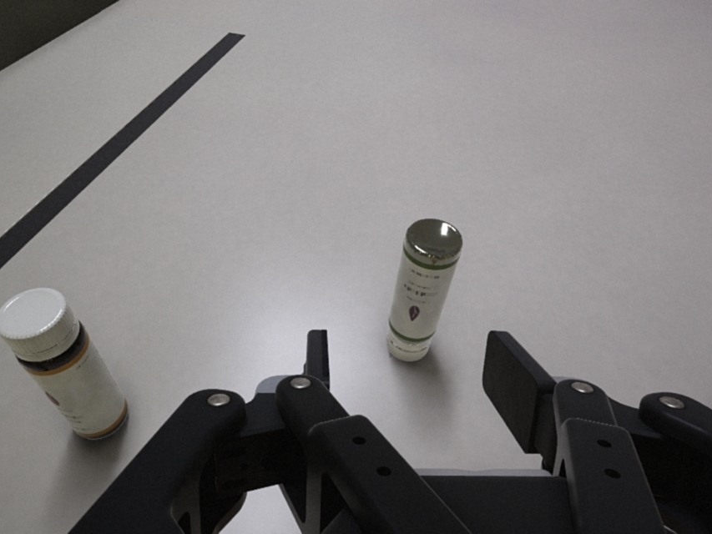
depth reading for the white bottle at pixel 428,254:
19.5 centimetres
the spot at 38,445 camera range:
20.9 centimetres
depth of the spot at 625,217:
34.4 centimetres
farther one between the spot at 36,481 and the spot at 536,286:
the spot at 536,286
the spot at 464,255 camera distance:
30.8 centimetres
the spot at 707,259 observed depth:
32.1 centimetres
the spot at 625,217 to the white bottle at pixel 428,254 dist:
21.8 centimetres
